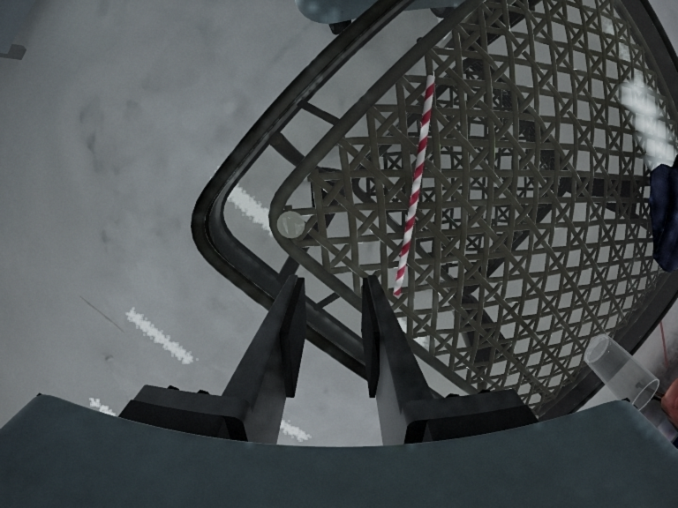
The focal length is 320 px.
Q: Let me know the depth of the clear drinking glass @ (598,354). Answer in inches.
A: 12.8 in
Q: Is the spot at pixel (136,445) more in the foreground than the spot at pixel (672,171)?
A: yes
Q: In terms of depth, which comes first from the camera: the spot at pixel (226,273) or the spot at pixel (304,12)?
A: the spot at pixel (226,273)
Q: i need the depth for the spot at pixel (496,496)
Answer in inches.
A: 1.3 in
